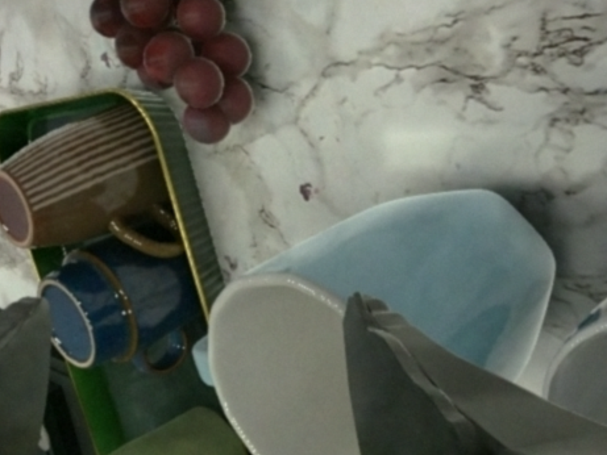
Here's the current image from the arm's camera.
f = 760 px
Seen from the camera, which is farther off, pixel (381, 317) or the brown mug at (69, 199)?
The brown mug at (69, 199)
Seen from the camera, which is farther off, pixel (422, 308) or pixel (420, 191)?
Pixel (420, 191)
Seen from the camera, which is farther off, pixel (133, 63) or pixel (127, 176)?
Pixel (127, 176)
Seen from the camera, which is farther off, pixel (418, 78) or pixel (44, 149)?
Pixel (44, 149)
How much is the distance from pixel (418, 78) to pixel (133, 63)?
127 millimeters
